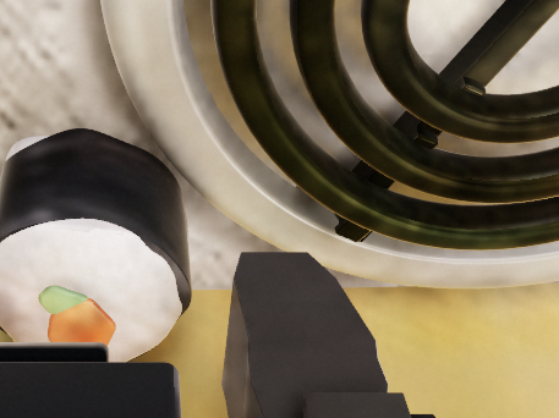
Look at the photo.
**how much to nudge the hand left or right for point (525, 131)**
Right 70 millimetres.

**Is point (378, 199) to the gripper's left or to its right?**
Right.

